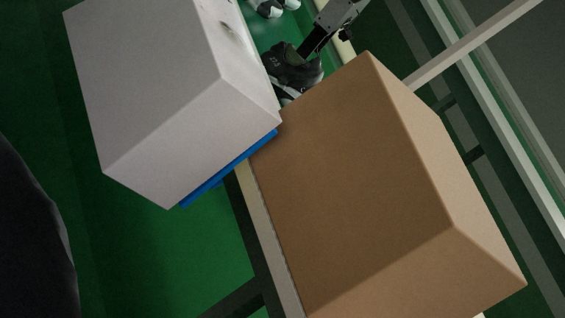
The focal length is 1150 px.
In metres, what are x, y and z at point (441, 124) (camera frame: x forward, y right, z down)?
(2.048, 0.285, -0.061)

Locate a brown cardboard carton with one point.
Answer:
[390, 230]

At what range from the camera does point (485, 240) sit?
1760 mm

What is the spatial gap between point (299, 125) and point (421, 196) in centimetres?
29.5

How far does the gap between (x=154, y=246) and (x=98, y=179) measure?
230 millimetres

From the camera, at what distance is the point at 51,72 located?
315.6 cm

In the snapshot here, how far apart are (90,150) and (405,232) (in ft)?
5.05

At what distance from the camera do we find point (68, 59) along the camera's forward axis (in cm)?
330.1

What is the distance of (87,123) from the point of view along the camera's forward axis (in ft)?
10.32

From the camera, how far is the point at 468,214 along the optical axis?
1777 millimetres

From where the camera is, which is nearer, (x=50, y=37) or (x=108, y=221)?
(x=108, y=221)

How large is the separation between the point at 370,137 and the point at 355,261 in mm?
211

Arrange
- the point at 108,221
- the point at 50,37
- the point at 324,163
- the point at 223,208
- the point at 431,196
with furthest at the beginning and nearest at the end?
the point at 223,208 → the point at 50,37 → the point at 108,221 → the point at 324,163 → the point at 431,196

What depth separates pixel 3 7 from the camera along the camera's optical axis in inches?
124.09

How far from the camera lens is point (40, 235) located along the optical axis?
205.6cm

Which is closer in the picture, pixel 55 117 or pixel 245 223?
pixel 245 223

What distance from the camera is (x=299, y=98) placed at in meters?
1.94

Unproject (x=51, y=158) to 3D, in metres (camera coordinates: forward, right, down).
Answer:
(2.858, -0.576, -0.001)
